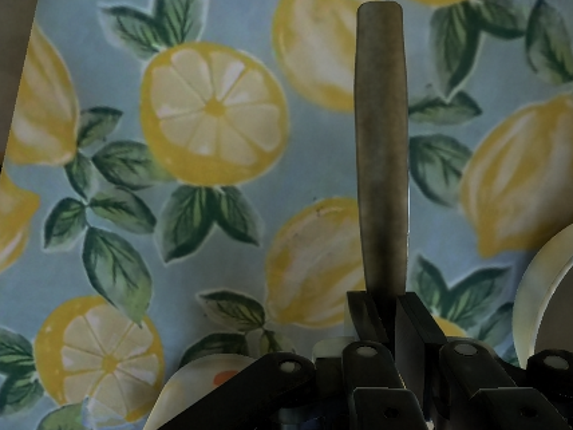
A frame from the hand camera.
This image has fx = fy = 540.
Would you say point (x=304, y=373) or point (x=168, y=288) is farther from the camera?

point (x=168, y=288)

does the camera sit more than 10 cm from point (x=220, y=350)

yep

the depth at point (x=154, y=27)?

around 27.9 cm

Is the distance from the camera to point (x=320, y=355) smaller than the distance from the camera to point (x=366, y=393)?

nope

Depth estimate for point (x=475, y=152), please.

around 28.7 cm

